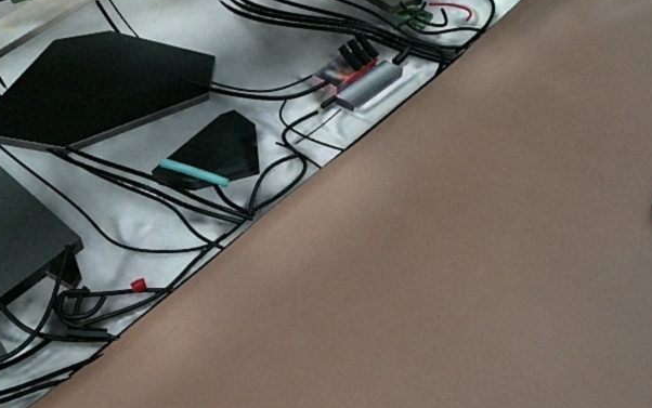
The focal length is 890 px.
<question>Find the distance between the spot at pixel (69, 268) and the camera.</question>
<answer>95.5 centimetres.</answer>
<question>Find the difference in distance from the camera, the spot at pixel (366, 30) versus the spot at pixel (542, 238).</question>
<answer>15.6 centimetres.</answer>
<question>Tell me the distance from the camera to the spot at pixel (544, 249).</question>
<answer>98.3 centimetres.</answer>
